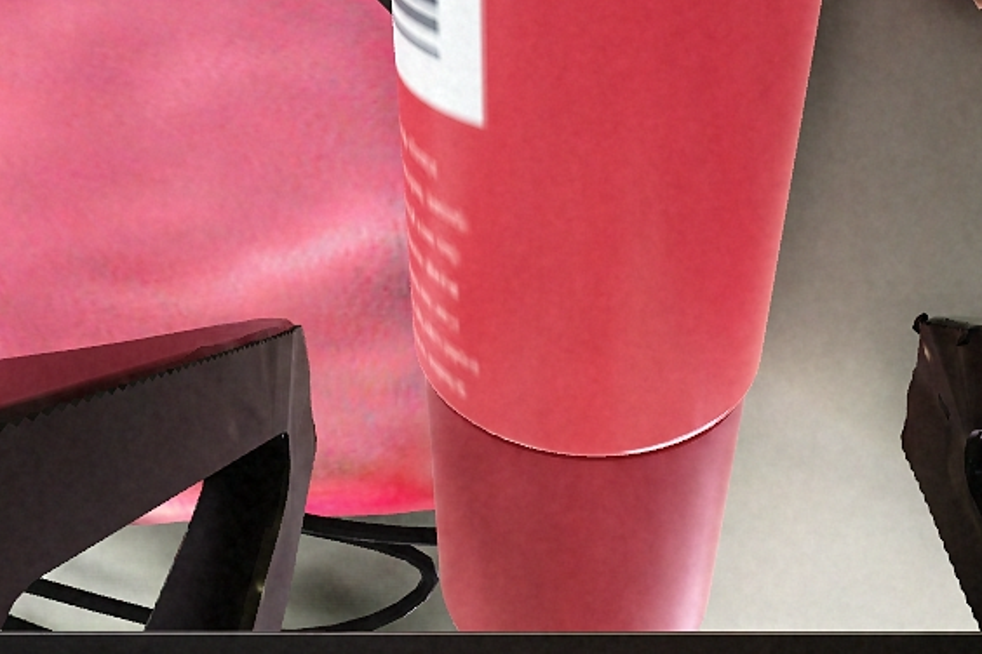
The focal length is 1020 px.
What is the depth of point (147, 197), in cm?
10.7
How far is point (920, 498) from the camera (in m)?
0.15
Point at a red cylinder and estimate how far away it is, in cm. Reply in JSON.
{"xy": [530, 117], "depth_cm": 7.4}
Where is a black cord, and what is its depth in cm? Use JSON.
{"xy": [401, 538], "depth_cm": 13.5}
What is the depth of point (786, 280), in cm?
12.7
